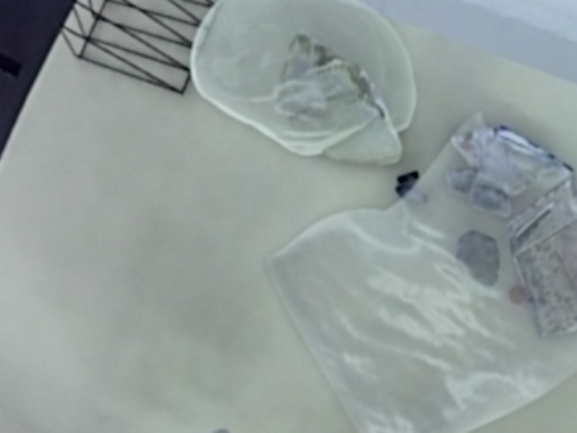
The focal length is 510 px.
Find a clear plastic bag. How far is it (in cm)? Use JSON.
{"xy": [279, 59], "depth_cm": 48.3}
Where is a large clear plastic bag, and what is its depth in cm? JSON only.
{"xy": [473, 304], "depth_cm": 49.5}
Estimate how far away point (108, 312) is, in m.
0.61
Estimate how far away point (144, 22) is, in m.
0.67
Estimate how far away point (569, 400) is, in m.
0.49
